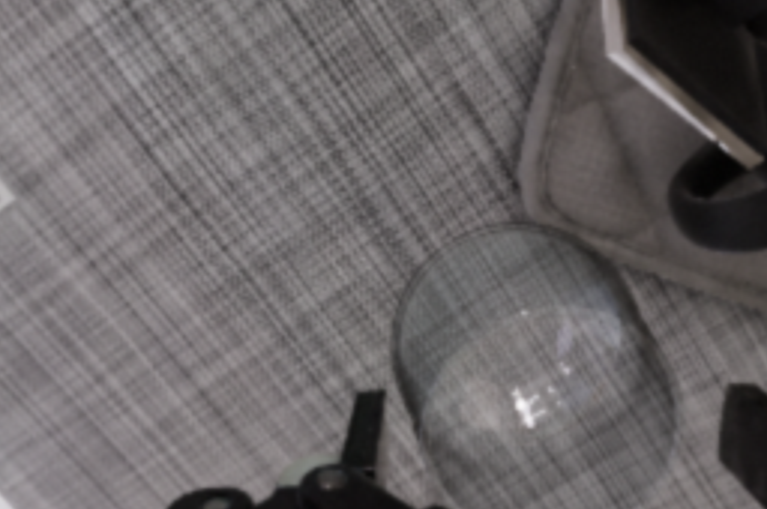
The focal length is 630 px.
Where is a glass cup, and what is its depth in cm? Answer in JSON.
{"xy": [552, 372], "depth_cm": 26.1}
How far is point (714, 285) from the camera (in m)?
0.260
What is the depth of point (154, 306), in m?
0.263
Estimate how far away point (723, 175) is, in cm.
22.1
